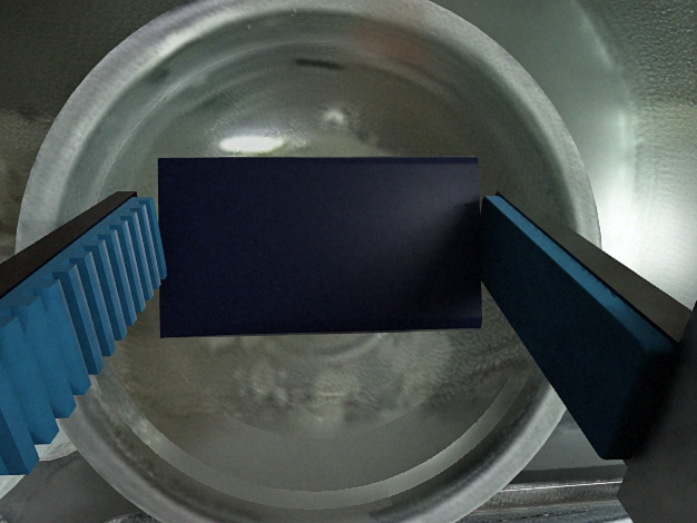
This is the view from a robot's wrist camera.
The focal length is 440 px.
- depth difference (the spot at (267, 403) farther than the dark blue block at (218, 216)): 101mm
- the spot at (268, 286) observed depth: 87mm
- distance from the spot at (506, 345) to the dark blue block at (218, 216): 135mm
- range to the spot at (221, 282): 87mm
